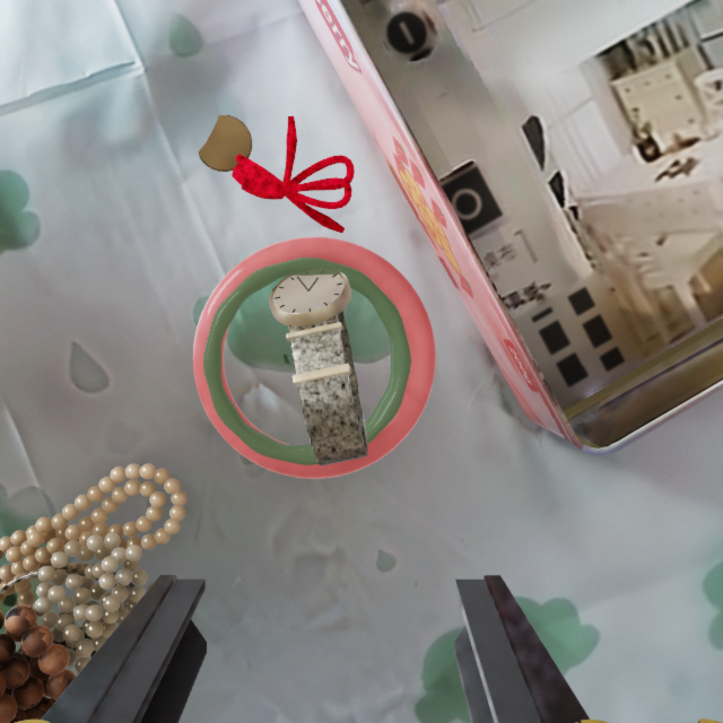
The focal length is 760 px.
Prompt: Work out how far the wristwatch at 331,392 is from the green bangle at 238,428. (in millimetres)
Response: 37 mm

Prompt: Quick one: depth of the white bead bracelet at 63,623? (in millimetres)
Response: 245 mm

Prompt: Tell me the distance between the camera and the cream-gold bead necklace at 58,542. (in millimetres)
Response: 264 mm

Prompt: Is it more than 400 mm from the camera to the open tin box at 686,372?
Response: no

